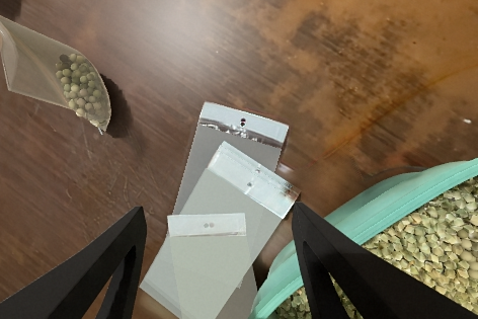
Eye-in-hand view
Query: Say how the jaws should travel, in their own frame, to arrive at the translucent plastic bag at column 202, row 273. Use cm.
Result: 1.6 left; 17.4 down; 9.2 forward
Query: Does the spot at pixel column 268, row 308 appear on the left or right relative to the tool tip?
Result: right
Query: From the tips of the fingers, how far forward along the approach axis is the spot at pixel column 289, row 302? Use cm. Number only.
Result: 6.1
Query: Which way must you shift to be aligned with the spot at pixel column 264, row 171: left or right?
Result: right
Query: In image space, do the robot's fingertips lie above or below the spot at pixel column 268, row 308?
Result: above
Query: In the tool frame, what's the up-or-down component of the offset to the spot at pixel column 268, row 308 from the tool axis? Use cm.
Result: 9.0 down
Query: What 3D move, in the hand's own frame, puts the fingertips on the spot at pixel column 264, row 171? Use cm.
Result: 4.8 right; 7.7 down; 13.6 forward
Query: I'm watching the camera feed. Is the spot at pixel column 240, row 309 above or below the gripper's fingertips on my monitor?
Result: below
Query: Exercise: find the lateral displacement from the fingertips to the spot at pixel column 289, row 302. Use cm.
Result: 6.5 right
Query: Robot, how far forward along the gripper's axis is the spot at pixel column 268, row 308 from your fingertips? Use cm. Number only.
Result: 1.2
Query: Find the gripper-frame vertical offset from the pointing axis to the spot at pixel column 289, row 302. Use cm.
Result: 17.0 down
